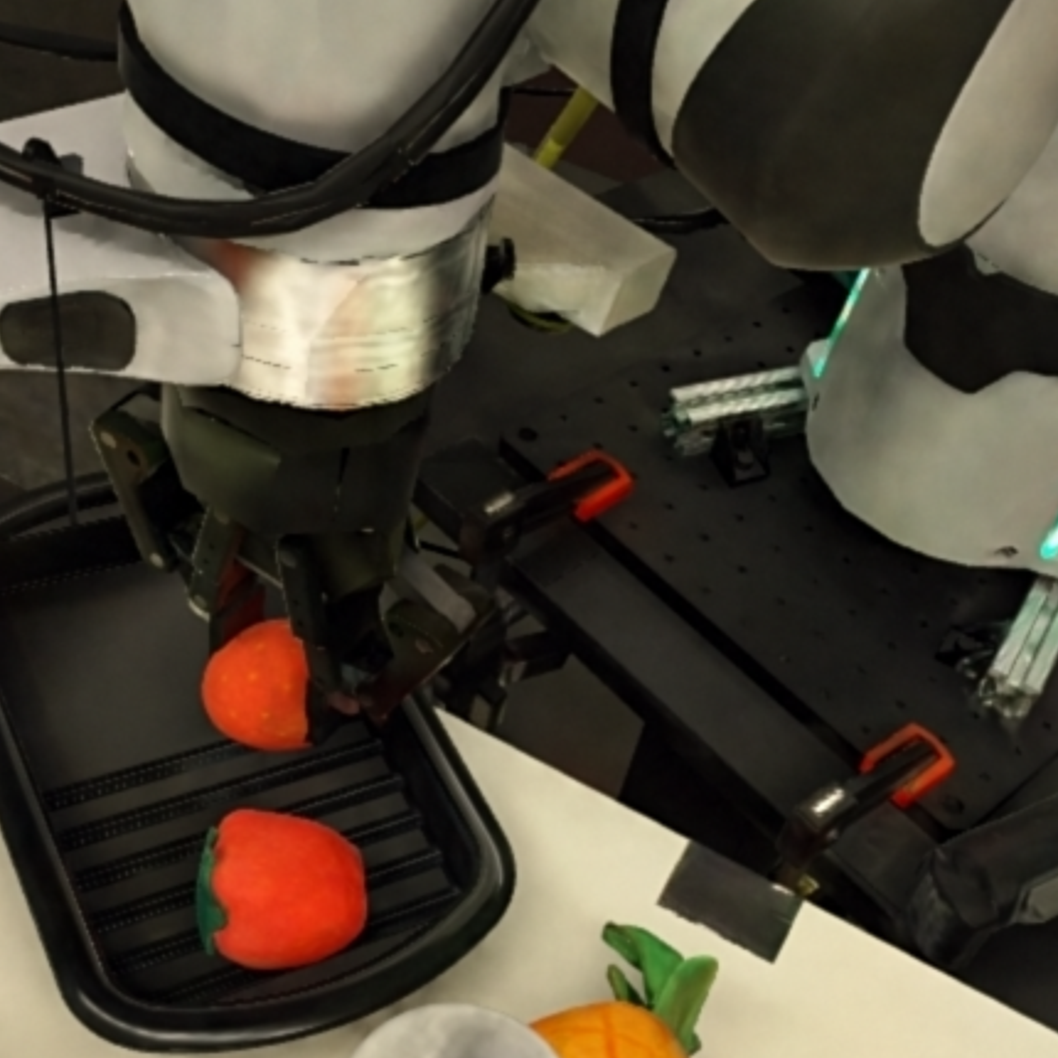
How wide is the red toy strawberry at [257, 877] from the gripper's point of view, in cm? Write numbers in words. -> Five centimetres
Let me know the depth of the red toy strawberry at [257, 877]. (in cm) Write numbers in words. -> Forty-eight centimetres
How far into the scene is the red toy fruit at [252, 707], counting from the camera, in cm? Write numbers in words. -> Fifty-one centimetres
